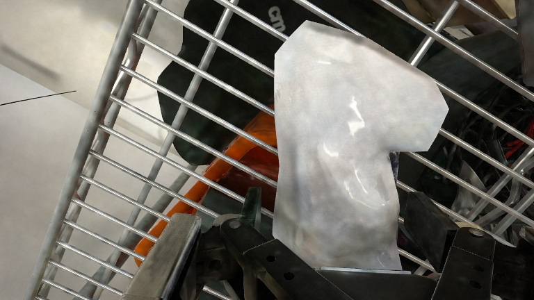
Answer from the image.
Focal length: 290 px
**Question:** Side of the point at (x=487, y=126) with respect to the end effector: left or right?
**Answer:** My answer: right.

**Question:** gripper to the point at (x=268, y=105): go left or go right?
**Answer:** Pretty sure it's left.

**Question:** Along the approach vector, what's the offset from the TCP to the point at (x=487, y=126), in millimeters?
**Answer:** Roughly 236 mm.

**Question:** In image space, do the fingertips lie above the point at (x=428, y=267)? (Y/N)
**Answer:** Y.

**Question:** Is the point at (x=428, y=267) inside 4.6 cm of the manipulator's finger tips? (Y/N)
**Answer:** N

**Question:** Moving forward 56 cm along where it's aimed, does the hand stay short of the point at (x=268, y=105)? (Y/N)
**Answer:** N

